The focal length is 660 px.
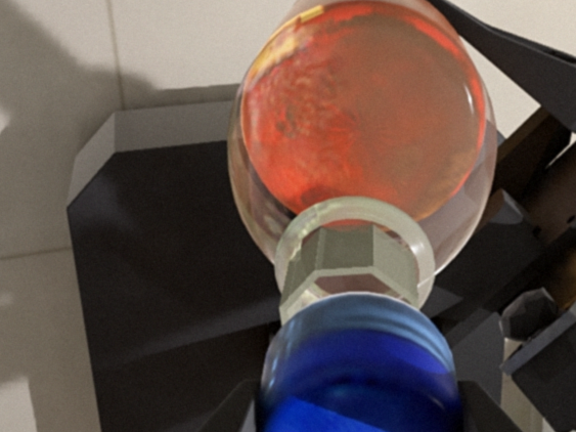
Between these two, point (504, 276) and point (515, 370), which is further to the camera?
point (504, 276)

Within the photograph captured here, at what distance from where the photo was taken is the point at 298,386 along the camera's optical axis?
9.6 cm

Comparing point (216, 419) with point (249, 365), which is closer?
point (216, 419)

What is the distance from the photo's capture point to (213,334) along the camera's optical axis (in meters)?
0.905

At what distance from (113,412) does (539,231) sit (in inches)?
30.97

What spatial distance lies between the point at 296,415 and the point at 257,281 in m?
0.798

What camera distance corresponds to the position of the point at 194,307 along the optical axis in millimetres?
884

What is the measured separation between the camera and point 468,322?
0.248 m

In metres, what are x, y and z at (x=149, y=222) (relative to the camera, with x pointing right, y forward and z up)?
(-0.168, 0.825, -0.007)

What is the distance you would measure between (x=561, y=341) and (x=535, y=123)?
12.0 centimetres

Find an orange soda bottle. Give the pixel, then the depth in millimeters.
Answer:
[408, 176], 142 millimeters

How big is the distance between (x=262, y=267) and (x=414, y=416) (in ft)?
2.602

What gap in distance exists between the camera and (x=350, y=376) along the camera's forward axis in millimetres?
94

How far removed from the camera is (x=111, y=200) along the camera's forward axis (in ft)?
2.632

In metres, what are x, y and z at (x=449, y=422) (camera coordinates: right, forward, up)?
(0.023, 0.096, -0.029)

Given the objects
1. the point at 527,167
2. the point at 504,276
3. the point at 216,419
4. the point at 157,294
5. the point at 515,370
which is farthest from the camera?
the point at 157,294

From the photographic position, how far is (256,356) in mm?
936

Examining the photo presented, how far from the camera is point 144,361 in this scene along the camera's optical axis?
0.896m
